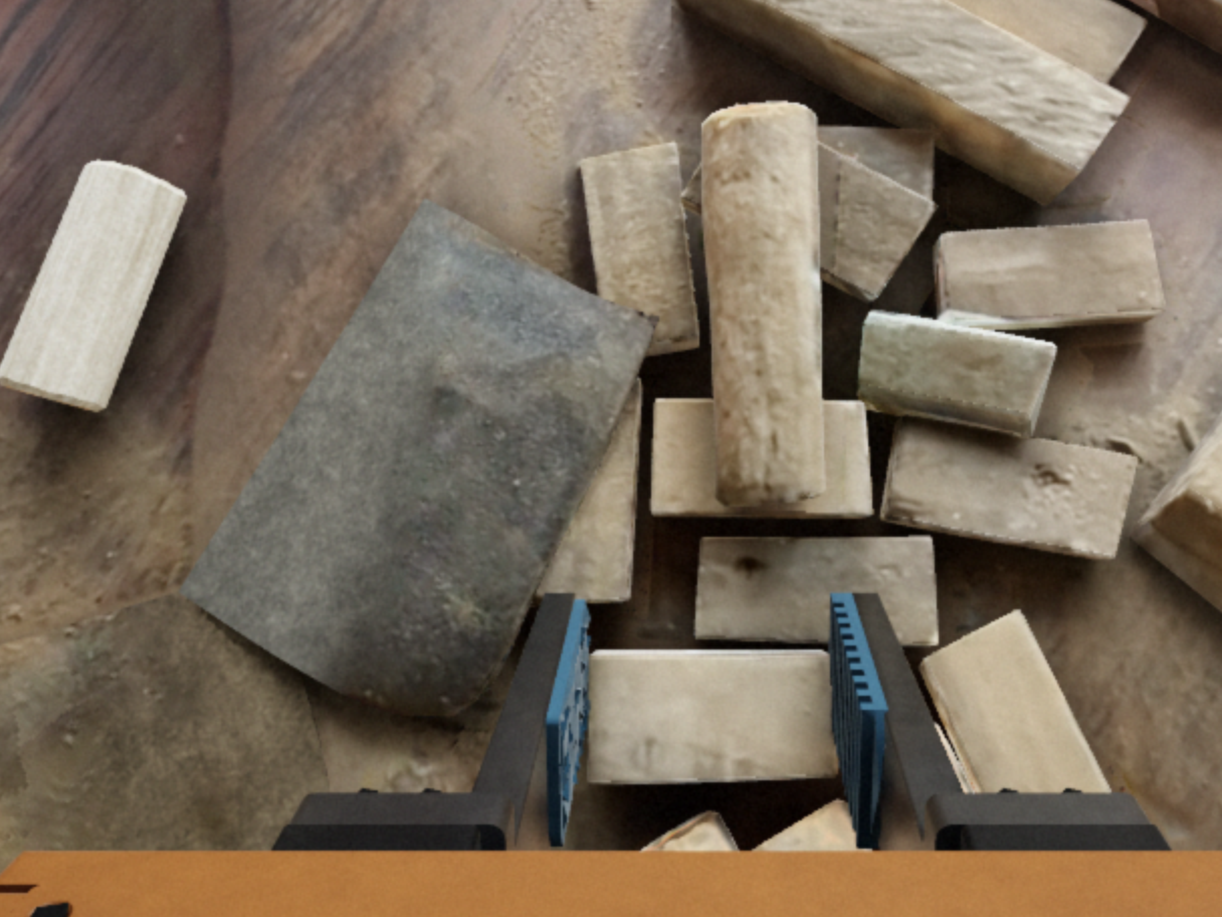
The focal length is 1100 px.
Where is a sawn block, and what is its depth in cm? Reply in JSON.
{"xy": [889, 31], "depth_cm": 23.2}
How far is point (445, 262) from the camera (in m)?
0.237
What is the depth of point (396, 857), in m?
0.120
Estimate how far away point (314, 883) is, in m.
0.116
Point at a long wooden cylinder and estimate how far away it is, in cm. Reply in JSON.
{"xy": [748, 143], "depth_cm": 20.4}
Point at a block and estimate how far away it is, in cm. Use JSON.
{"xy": [688, 720], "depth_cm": 20.4}
